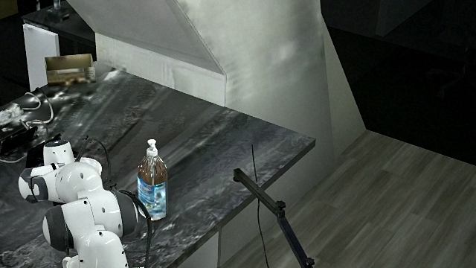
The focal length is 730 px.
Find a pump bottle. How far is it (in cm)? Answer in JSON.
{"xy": [156, 170], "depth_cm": 252.9}
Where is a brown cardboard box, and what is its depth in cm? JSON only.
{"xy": [64, 76], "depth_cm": 349.6}
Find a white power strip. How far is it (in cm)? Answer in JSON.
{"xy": [15, 110], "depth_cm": 320.7}
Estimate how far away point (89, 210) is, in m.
1.67
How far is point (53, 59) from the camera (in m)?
3.61
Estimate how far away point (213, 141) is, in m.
3.12
